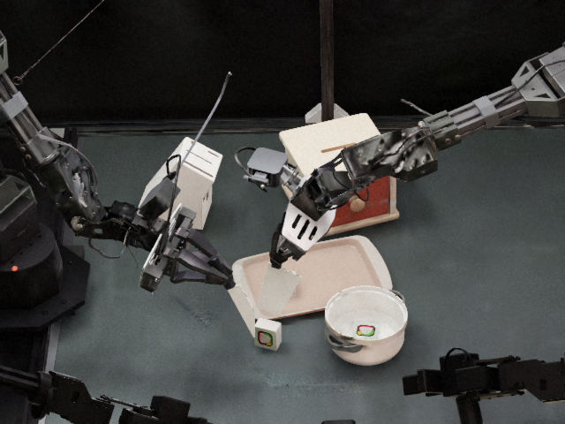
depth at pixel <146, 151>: 299 centimeters.
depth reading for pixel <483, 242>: 278 centimeters.
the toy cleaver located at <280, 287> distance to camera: 256 centimeters.
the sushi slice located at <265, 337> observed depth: 259 centimeters.
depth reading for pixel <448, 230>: 281 centimeters.
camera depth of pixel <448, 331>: 263 centimeters.
